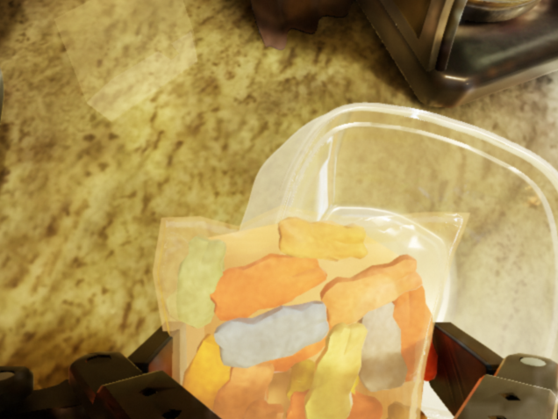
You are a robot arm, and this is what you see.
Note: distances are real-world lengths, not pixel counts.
how far is it the spot at (x=39, y=151) to the spot at (x=62, y=107)
about 3.9 cm

If I drew a straight line from the spot at (x=53, y=345) to the spot at (x=105, y=148), how long would it be?
about 14.1 cm

which one is more distant the spot at (x=39, y=151) or the spot at (x=53, y=345)
the spot at (x=39, y=151)

Report the depth value at the spot at (x=247, y=30).
about 34.6 cm

Which has the lower depth value, the spot at (x=4, y=306) or the spot at (x=105, y=148)?
the spot at (x=4, y=306)

the depth at the spot at (x=94, y=229)?
about 28.0 cm

Depth reading at the spot at (x=62, y=107)?
about 31.0 cm

